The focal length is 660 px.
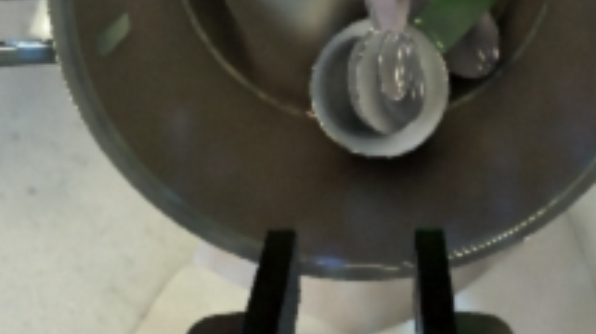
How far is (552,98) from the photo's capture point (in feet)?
0.767

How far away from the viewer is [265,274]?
0.503 ft

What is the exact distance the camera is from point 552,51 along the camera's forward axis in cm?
24.7

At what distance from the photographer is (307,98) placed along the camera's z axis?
0.305 metres

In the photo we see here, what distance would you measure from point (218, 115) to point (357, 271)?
0.086 metres

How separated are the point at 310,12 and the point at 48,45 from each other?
0.116 m

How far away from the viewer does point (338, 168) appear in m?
0.275

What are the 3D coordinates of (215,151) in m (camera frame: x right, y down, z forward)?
(-0.029, -0.006, 0.252)

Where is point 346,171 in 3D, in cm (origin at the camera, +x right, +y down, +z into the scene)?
(2.1, 0.1, 27.4)

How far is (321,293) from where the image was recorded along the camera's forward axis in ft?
1.137

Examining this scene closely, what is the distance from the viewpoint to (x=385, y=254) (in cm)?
23.0

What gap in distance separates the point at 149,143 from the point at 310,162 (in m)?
0.074

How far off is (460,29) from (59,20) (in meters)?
0.145

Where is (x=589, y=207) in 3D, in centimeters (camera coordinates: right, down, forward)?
(14.7, 2.1, 32.4)

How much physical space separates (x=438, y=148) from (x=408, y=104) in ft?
0.074

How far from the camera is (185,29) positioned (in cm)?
27.7

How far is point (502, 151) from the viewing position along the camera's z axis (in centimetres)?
24.4
